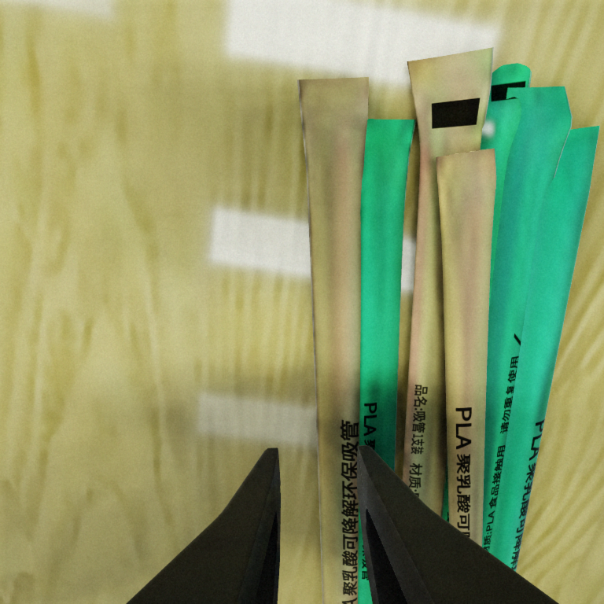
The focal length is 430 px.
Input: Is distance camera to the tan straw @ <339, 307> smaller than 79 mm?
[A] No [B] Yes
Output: [A] No
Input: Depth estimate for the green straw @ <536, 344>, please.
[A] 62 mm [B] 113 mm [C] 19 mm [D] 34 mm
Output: [B] 113 mm
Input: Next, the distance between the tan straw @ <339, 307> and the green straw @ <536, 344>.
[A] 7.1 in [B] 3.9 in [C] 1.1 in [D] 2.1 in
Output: [D] 2.1 in
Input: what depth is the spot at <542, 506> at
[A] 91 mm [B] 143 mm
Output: [B] 143 mm
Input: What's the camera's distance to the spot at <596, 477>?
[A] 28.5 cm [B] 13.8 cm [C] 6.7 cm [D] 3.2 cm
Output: [B] 13.8 cm
